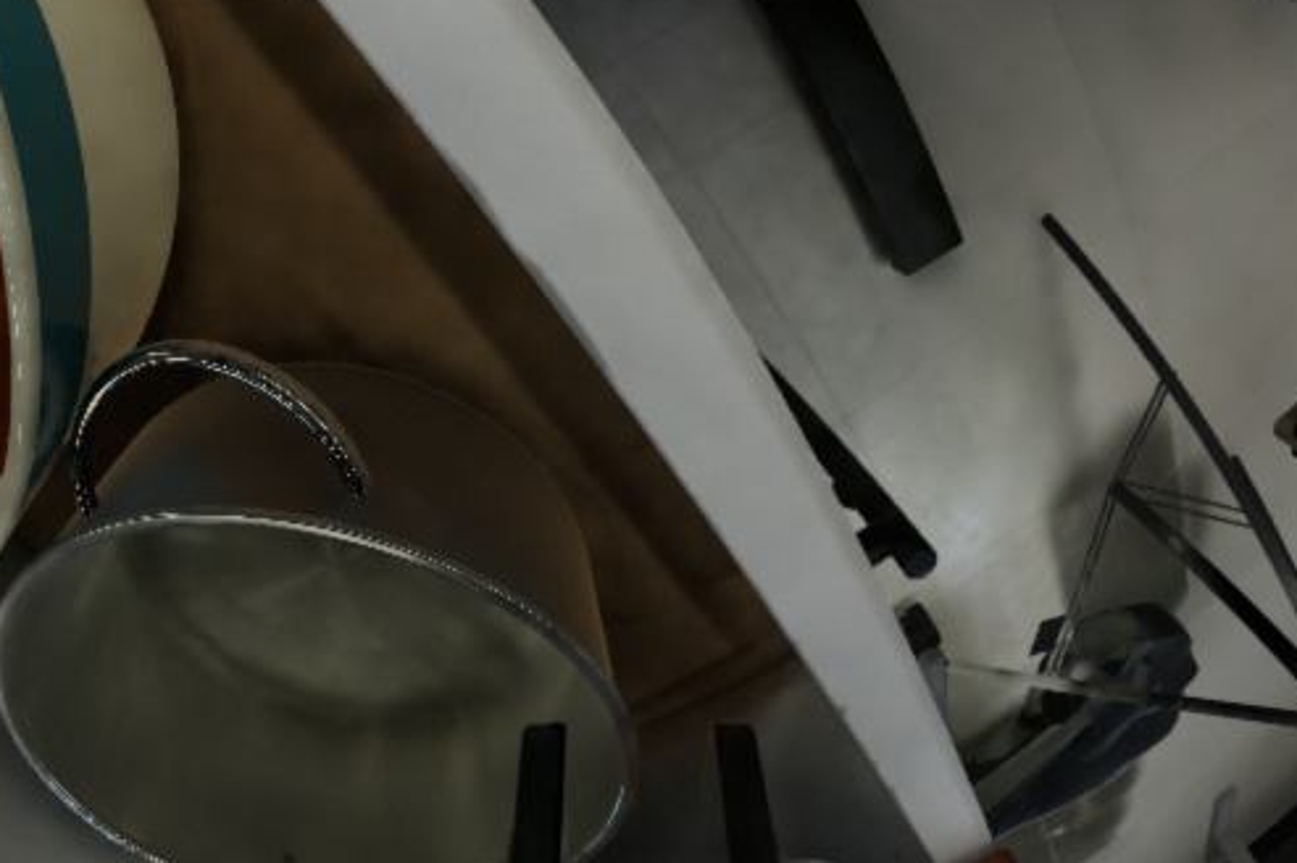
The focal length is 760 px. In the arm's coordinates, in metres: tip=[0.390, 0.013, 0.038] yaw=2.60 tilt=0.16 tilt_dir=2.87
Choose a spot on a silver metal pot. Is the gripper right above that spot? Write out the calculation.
Silver metal pot: pixel (174, 666)
Where the gripper would land: (591, 561)
Offset right in the image ≈ -0.109 m
Offset up in the image ≈ -0.022 m
Image right, in the arm's axes = (cos(yaw), sin(yaw)) = (cos(2.60), sin(2.60)) = (-0.857, 0.516)
Image up, in the arm's axes = (-sin(yaw), cos(yaw)) = (-0.516, -0.857)
Move = offset right × image right + offset up × image up = -0.109 × (-0.857, 0.516) + (-0.022) × (-0.516, -0.857) = (0.105, -0.037) m
New position = tip + move = (0.390, 0.013) + (0.105, -0.037) = (0.495, -0.024) m
Distance to move = √(0.105² + (-0.037)²) = 0.111 m
Lined up (within 0.02 m)? 0.111 ≥ 0.02, so no
